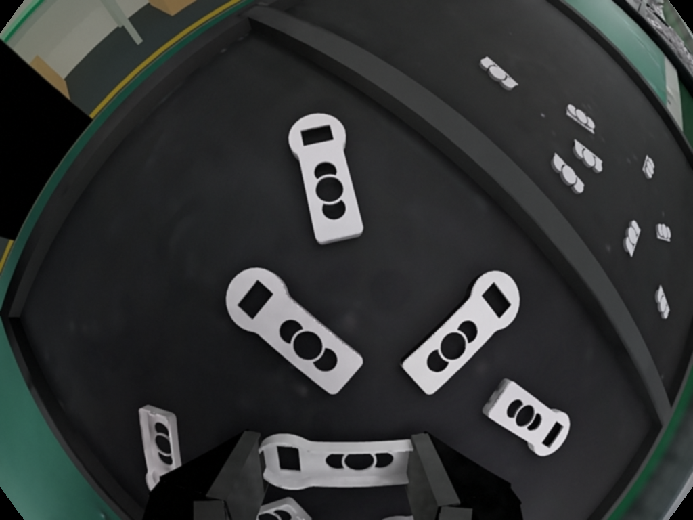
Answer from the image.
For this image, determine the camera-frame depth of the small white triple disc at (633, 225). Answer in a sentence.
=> In camera coordinates, the small white triple disc at (633, 225) has a depth of 0.114 meters.
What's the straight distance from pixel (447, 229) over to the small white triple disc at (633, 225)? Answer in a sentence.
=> The segment joining pixel (447, 229) and the small white triple disc at (633, 225) has a length of 0.140 meters.
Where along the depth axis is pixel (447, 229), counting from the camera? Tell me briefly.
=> Along the camera's viewing axis, pixel (447, 229) is 0.114 meters out.
